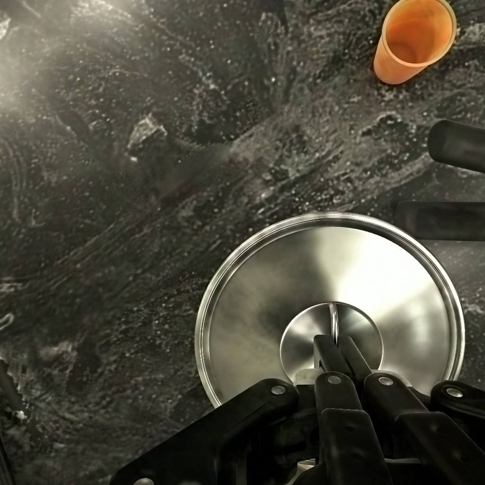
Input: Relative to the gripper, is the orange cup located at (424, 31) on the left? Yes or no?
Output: no
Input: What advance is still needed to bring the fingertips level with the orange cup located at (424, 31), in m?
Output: 0.12 m
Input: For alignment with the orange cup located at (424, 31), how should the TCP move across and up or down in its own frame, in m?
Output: right: 0.08 m, then up: 0.17 m
